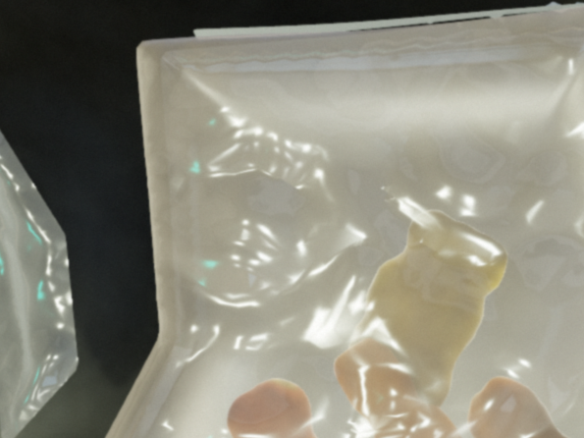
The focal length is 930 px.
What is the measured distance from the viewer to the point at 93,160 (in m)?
0.15

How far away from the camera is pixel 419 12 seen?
0.14m

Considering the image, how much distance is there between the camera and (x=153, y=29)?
14.7 cm

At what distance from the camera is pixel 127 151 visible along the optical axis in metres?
0.15

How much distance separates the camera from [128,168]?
147 millimetres

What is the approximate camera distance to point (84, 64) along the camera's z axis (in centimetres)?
14.8
